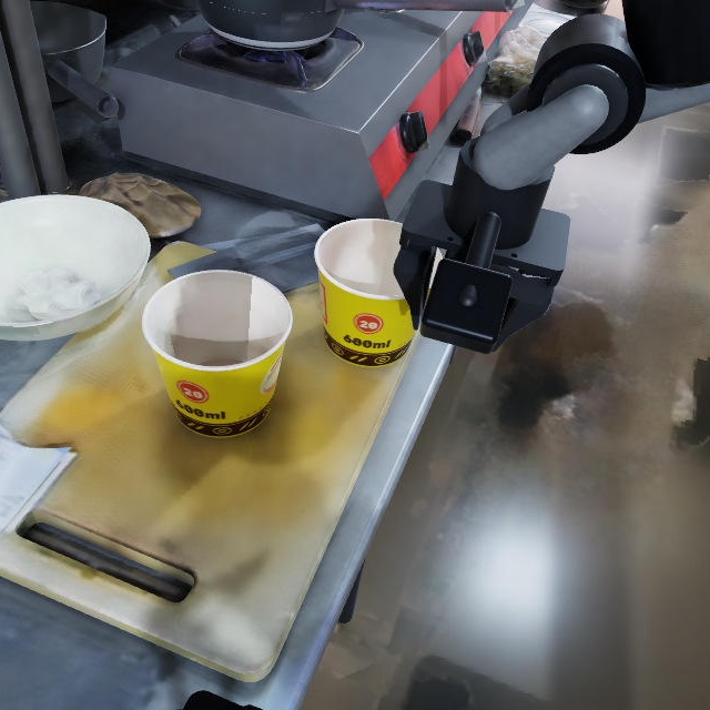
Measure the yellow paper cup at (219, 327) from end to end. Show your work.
Actual span ≈ 13.7 cm
Edges: (197, 271), (258, 424)
Span in the image = √((258 − 197)² + (424 − 271)²) = 165 px
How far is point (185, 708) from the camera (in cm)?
26.4
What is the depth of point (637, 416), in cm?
178.5
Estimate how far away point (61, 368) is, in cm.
61.3
